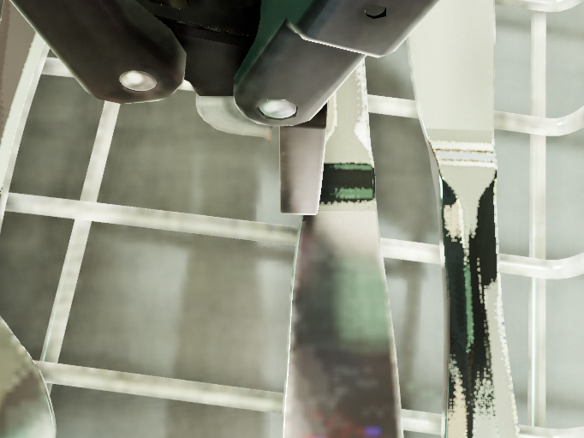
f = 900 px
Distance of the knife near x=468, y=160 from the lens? 7 inches
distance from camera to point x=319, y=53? 4 inches
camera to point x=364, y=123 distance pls 7 inches
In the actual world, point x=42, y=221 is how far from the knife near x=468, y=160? 4 inches
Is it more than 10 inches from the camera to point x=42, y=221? Nope
